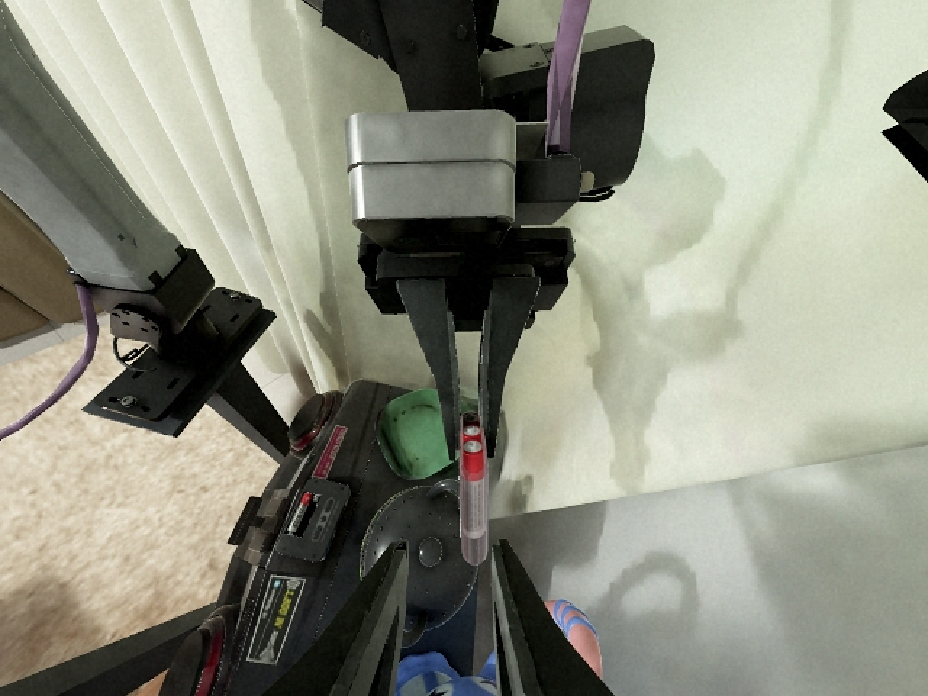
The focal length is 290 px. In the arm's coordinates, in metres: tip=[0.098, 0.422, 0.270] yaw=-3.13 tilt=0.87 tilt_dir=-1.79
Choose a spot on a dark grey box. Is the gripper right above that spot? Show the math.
Dark grey box: at (325, 498)
Where the gripper would land: (397, 546)
Error right in the image ≈ -0.092 m
Error up in the image ≈ 0.051 m
Image right, in the arm's axes = (cos(yaw), sin(yaw)) = (cos(-3.13), sin(-3.13)) = (-1.000, -0.012)
Image up, in the arm's axes = (-sin(yaw), cos(yaw)) = (0.012, -1.000)
Move = error right × image right + error up × image up = -0.092 × (-1.000, -0.012) + 0.051 × (0.012, -1.000) = (0.093, -0.050) m
Goal = tip + move = (0.098, 0.422) + (0.093, -0.050) = (0.191, 0.372) m
Distance to move = √(0.093² + (-0.050)²) = 0.106 m
Lined up (within 0.02 m)? 0.106 ≥ 0.02, so no
